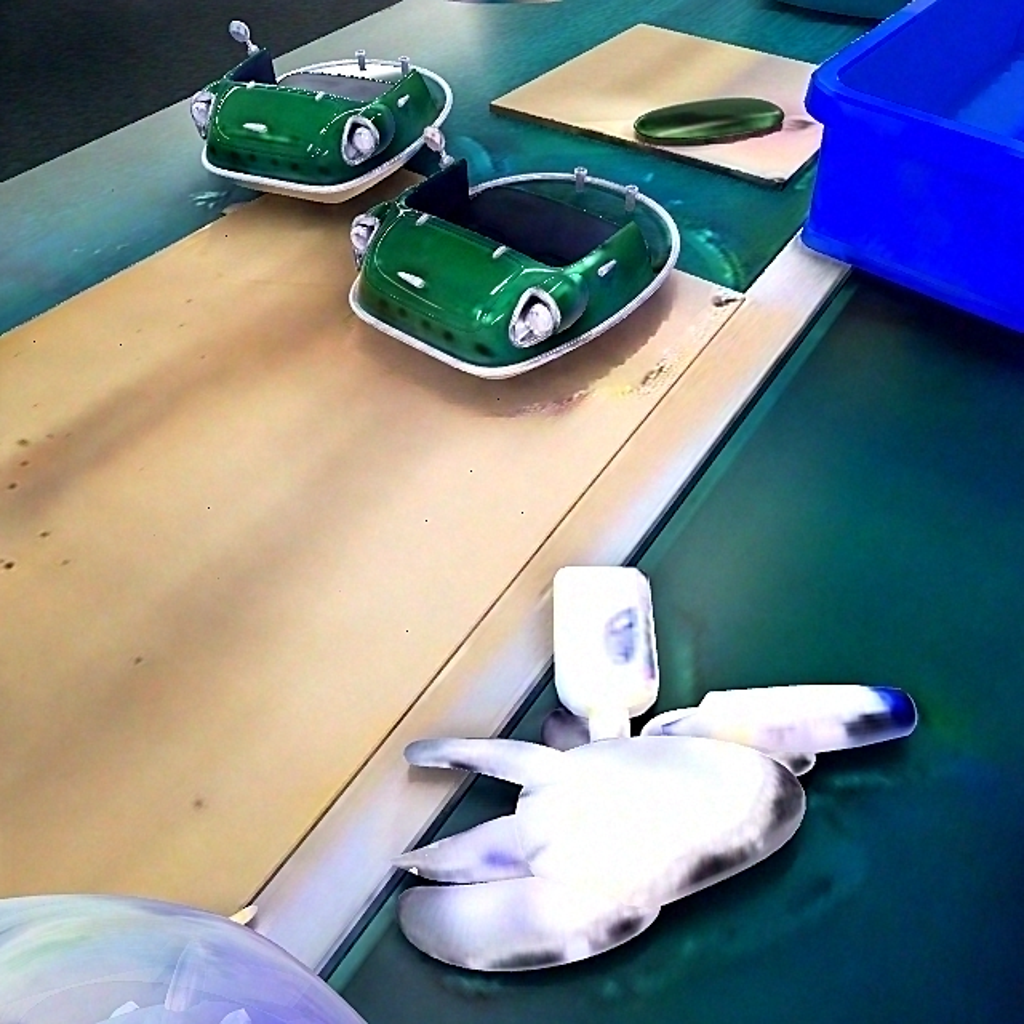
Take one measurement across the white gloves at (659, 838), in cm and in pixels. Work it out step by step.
Physical size ≈ 11.0 cm
Opposite edges: (438, 841), (790, 837)
Apparent size = sqrt((790 - 438)^2 + (841 - 837)^2) = 352 px
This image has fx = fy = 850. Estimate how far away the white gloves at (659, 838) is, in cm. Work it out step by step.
Distance from the camera = focal length * physical size / apparent size = 850 * 11.0 / 352 = 26.6 cm
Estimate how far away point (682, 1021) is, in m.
0.244
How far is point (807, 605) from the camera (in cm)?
34.1
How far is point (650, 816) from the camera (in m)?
0.259
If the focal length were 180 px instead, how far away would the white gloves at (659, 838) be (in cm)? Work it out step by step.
Distance from the camera = focal length * physical size / apparent size = 180 * 11.0 / 352 = 5.6 cm
